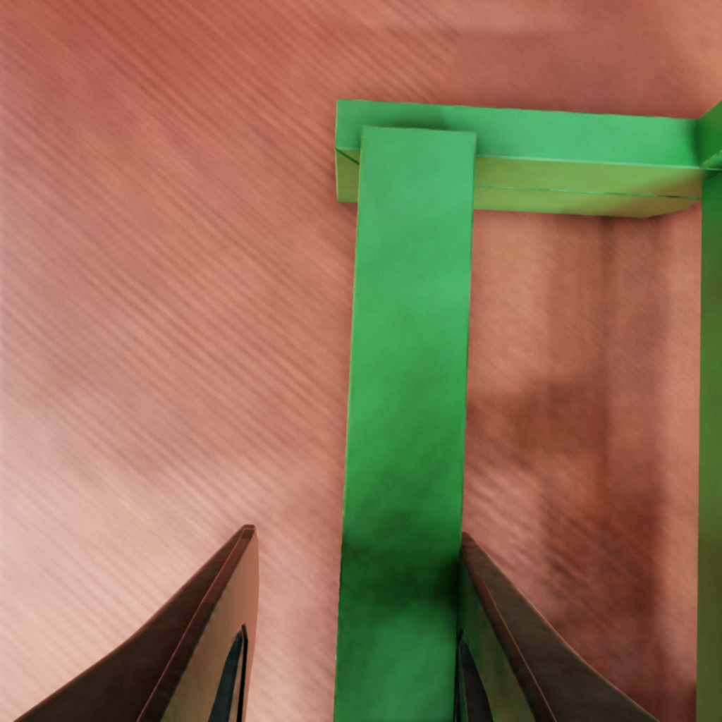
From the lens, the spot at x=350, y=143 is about 97 mm away.
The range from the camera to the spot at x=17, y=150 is 123 mm.
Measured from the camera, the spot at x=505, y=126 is 98 mm away.
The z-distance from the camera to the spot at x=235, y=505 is 120 mm.
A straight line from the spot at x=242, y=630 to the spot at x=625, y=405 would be 82 mm long.
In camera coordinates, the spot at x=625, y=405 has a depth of 123 mm.
